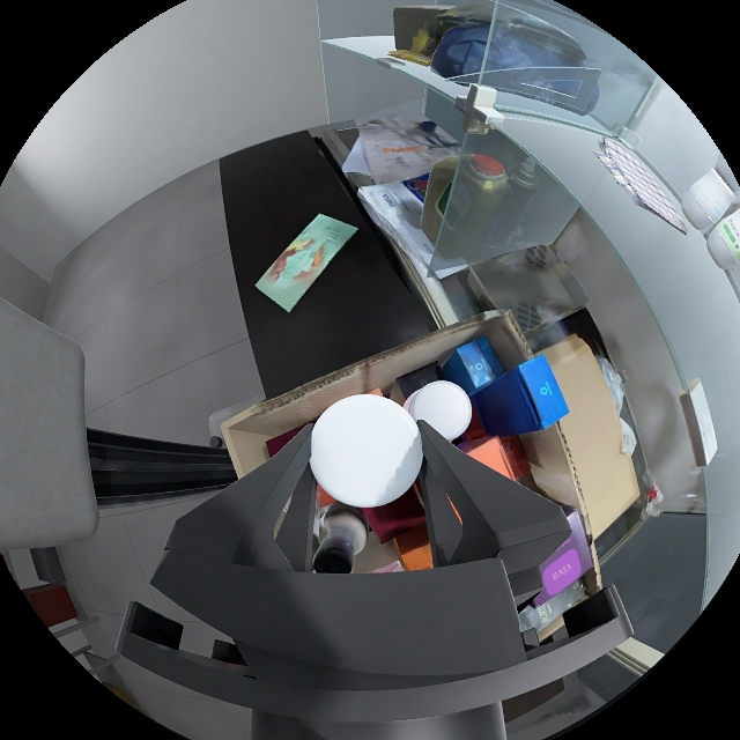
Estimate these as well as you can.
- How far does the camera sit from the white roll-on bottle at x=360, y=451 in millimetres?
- 107 millimetres
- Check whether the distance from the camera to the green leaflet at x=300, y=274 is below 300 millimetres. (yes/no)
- no
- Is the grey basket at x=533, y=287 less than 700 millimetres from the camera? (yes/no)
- yes
